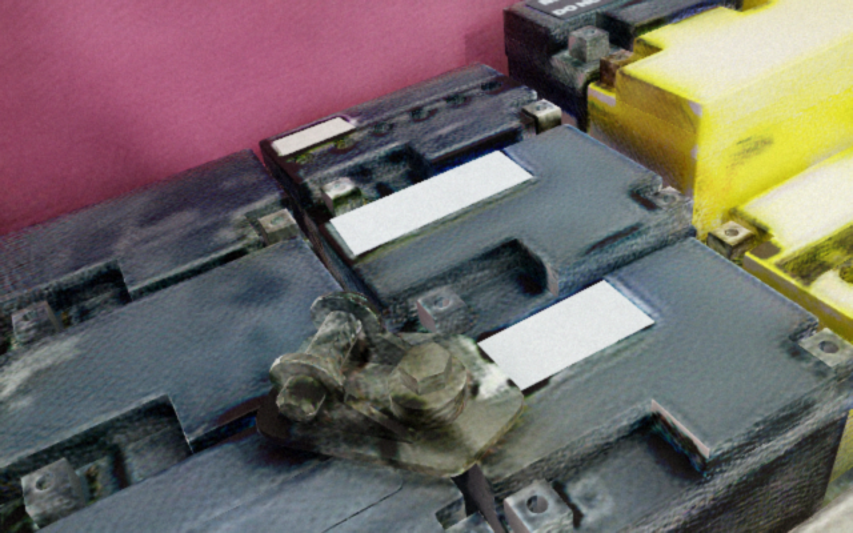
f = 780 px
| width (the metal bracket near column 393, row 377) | 5.6 cm |
